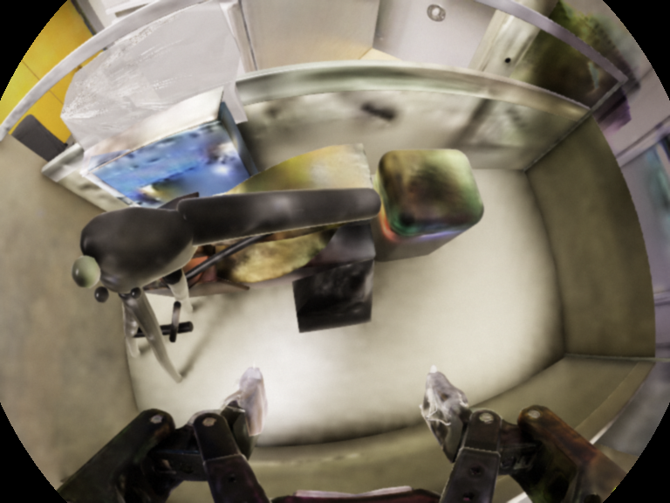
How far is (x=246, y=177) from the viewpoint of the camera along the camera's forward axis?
0.714 feet

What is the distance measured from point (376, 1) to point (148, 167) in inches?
25.75

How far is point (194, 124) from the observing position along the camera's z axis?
13.7 centimetres

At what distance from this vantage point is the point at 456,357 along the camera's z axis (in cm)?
26.1

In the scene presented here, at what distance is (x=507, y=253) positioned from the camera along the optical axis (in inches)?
11.53

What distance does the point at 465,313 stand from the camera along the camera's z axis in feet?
0.897

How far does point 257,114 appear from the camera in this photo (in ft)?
0.590

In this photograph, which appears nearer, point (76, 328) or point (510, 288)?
point (76, 328)

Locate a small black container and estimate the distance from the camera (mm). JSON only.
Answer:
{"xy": [324, 301], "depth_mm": 162}

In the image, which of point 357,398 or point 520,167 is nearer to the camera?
point 357,398

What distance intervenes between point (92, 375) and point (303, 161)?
1.092ft

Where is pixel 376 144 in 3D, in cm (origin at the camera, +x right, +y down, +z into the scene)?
(4.4, -11.3, 24.9)

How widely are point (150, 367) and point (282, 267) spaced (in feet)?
0.844

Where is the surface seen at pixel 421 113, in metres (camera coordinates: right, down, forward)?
(0.081, -0.129, 0.203)

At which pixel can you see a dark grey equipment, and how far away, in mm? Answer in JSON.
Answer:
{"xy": [124, 269], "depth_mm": 57}

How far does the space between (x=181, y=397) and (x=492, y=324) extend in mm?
403

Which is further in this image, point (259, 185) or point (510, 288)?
point (510, 288)

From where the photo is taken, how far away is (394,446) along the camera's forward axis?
204 millimetres

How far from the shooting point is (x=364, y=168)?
0.169 metres
